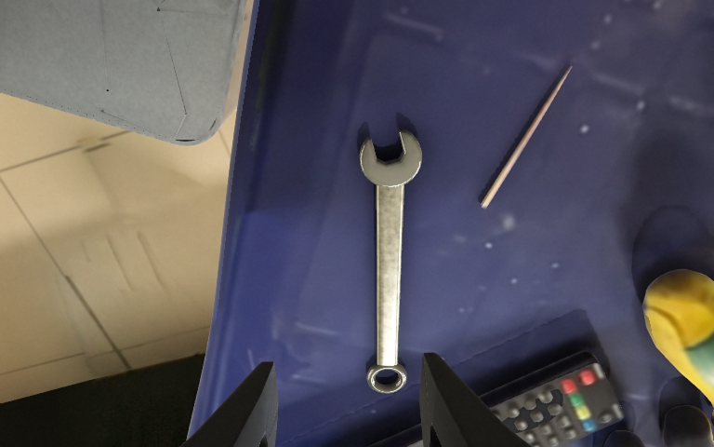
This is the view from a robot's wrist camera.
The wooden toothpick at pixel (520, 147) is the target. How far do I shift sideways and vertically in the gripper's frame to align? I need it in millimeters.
61 to the right; 24 up
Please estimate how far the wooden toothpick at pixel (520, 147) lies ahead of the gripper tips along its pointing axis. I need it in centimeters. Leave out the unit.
8.8
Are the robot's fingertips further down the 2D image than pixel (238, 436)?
No.
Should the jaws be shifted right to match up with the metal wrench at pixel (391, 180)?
Yes.
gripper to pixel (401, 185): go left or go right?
right
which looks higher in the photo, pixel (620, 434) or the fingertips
The fingertips.
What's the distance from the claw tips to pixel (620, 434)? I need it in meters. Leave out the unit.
0.192
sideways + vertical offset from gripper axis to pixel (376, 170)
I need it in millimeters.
10 to the right; 16 up
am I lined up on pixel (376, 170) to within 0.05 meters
Yes.
